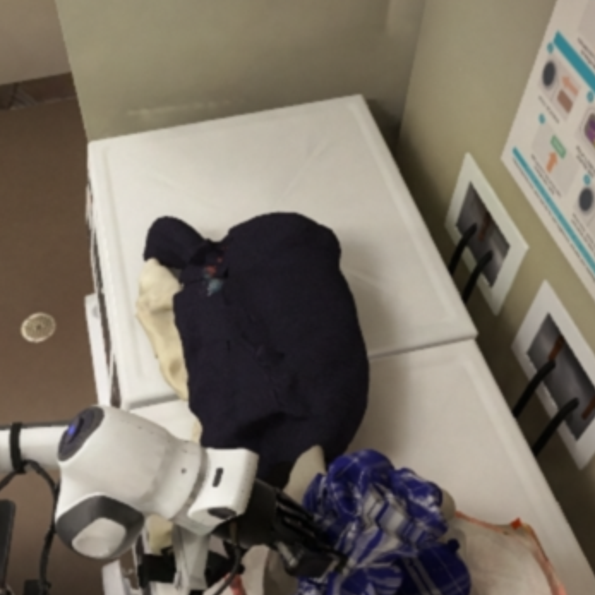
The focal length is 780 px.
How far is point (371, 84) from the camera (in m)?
1.831
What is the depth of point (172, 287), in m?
1.411
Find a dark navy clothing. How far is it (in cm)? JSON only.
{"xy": [297, 372], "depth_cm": 117.6}
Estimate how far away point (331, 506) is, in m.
0.921
